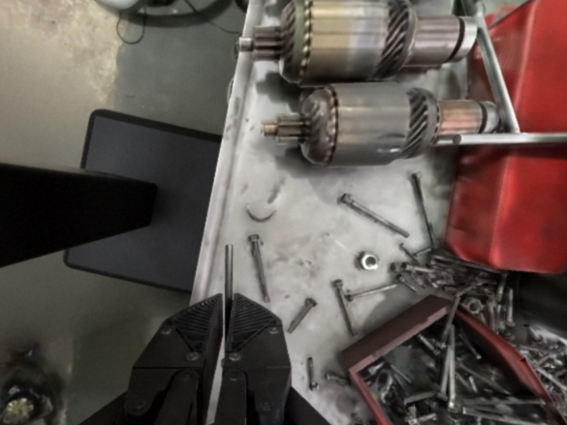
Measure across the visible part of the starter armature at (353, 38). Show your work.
Actual span: about 16.1 cm
Edge pixels: (239, 40), (475, 36)
Span in the image = sqrt((475 - 239)^2 + (40 - 36)^2) = 236 px
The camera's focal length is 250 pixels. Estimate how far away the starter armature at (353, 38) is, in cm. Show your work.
Depth = focal length * actual span / span in the image = 250 * 16.1 / 236 = 17.1 cm
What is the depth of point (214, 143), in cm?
85.1
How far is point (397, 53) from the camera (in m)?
0.170
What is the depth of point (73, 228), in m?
0.480
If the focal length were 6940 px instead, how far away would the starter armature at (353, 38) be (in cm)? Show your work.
Depth = focal length * actual span / span in the image = 6940 * 16.1 / 236 = 473.4 cm
